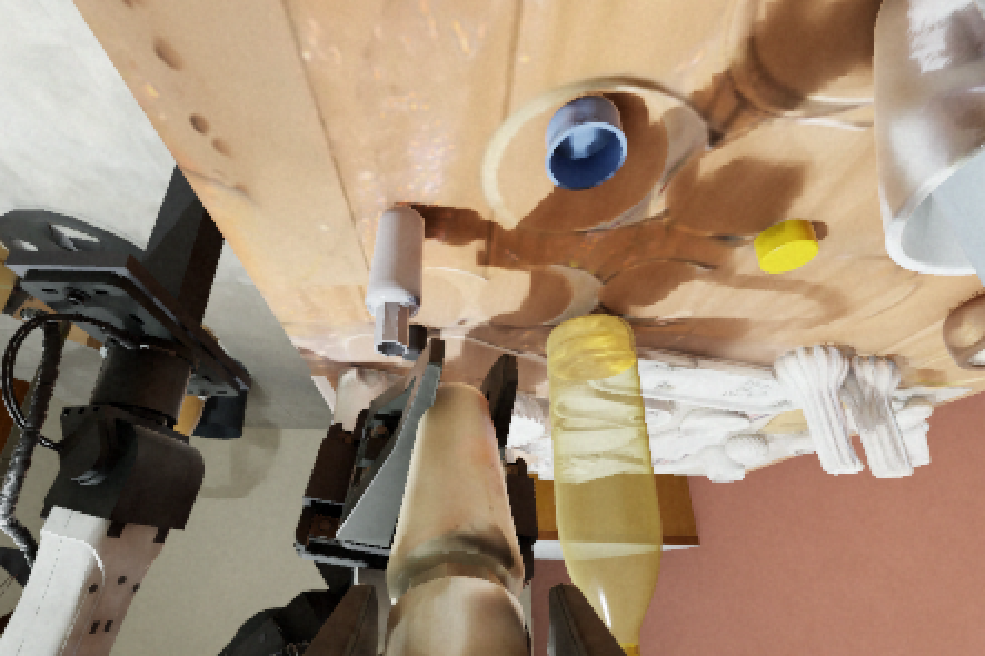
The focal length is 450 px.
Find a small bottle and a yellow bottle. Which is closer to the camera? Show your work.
Small bottle: at (399, 274), depth ~ 22.7 cm
Yellow bottle: at (592, 539), depth ~ 28.2 cm
Depths: 22.7 < 28.2
Answer: small bottle
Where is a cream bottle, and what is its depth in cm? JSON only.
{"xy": [441, 494], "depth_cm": 10.5}
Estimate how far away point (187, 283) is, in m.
0.401
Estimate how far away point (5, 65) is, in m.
0.984
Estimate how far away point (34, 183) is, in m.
1.285
